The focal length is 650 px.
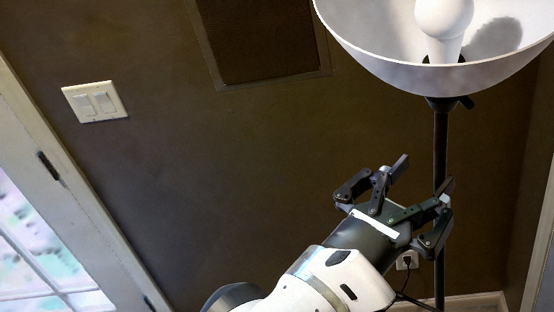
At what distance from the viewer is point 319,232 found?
1.885 meters

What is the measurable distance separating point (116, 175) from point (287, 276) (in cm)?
106.4

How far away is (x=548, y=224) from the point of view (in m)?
1.478

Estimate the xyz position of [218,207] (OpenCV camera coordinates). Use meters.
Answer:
(-0.159, 0.141, 1.780)

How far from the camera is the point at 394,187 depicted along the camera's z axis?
1.726 m

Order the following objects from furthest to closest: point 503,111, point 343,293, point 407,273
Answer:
point 407,273 > point 503,111 > point 343,293

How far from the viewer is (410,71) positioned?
555 millimetres

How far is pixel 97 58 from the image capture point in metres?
1.363

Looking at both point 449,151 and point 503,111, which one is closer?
point 503,111

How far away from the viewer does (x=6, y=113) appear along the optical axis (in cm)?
148.2

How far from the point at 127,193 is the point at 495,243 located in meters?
1.089

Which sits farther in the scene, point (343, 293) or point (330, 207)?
point (330, 207)

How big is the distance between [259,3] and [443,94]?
2.379 ft

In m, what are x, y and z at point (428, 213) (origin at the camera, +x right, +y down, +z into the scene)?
(0.178, 0.067, 0.761)

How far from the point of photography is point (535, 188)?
1.573 m

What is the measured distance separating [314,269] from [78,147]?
1.055m

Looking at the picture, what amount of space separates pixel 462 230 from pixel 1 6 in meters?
1.343

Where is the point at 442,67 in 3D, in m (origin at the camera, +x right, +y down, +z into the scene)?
(0.136, -0.073, 0.535)

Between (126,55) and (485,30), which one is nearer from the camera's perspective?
(485,30)

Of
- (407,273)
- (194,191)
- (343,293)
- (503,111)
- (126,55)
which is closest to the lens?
(343,293)

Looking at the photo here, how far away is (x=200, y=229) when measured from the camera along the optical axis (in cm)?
185.9

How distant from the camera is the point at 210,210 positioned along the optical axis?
70.44 inches

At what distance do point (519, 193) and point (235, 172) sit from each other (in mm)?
765
